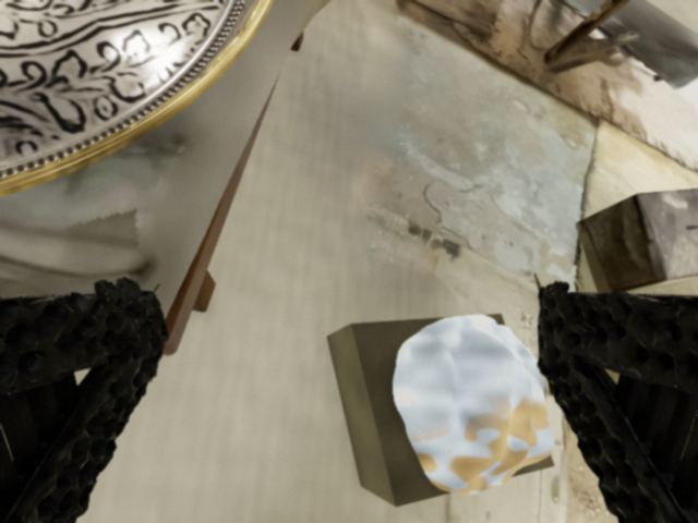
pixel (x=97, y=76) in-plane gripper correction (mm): left: 94 and up: 63
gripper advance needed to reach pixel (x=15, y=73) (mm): 64
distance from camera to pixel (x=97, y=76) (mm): 141
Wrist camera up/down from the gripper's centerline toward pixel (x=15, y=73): up
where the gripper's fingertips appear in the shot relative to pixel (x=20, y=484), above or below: above
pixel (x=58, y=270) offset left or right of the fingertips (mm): left: 98
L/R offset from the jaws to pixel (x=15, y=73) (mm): left: 117
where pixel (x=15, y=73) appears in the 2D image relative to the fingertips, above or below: above
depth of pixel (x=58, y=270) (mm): 128
